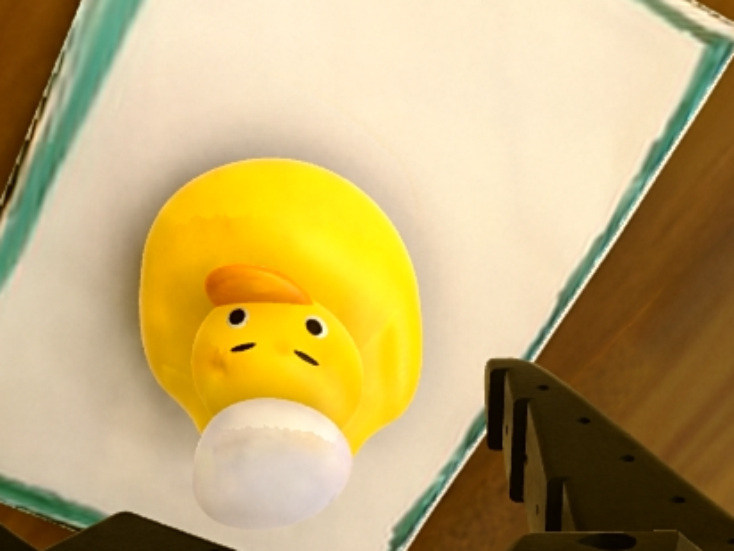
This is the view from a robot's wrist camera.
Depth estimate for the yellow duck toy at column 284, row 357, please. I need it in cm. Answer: 20.2cm.
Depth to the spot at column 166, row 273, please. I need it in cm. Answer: 22.9cm.
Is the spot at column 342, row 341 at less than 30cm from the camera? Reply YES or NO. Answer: YES.
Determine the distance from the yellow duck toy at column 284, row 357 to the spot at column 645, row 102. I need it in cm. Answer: 8.4cm.
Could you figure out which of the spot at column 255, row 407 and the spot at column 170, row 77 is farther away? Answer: The spot at column 170, row 77.
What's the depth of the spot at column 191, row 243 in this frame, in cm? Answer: 22.5cm.
